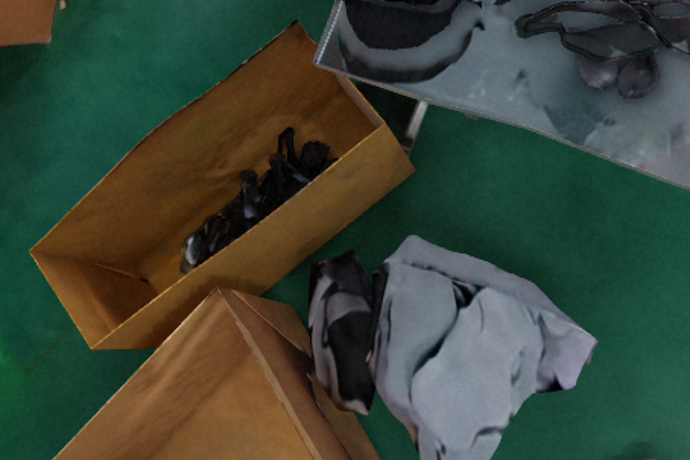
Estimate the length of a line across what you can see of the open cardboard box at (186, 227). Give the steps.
Actual size ~ 99.1 cm
Endpoints: (72, 320), (358, 90)
Apparent size = sqrt((358 - 72)**2 + (320 - 90)**2) = 367 px
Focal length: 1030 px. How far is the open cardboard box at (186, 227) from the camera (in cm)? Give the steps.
Distance from the camera = focal length * actual size / apparent size = 1030 * 99.1 / 367 = 278.1 cm
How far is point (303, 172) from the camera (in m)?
2.818
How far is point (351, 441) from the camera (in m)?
2.589
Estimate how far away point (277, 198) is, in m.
2.802
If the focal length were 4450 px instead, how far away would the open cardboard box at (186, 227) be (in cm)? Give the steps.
Distance from the camera = focal length * actual size / apparent size = 4450 * 99.1 / 367 = 1201.6 cm
